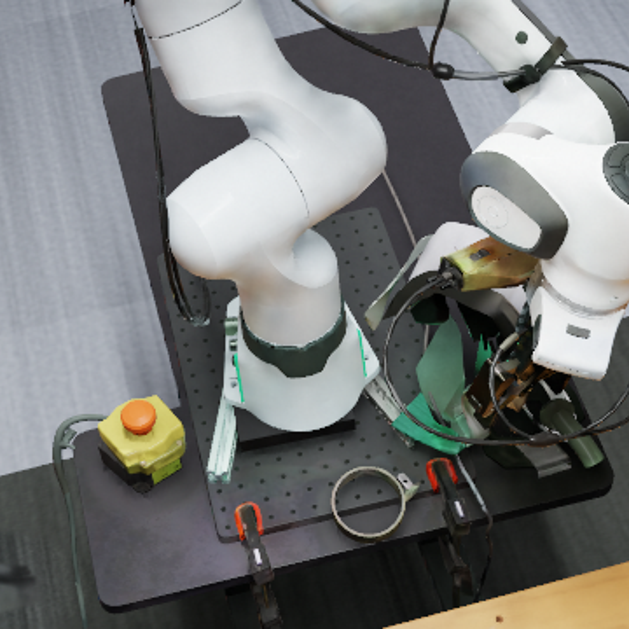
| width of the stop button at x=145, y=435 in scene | 0.11 meters |
